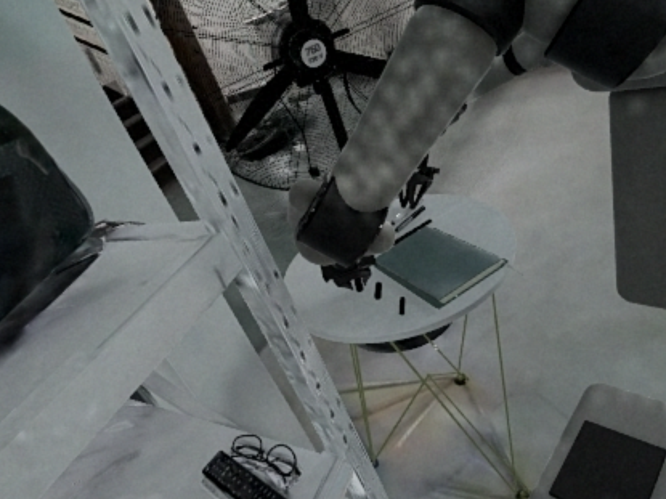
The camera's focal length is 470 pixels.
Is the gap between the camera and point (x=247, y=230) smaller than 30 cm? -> No.
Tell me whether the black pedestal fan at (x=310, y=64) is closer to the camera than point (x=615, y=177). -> No.
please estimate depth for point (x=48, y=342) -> 42.3 cm.
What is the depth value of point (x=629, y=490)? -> 92.5 cm.
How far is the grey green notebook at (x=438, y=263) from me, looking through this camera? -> 90.2 cm.
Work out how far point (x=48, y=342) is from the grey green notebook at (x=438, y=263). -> 67.1 cm.
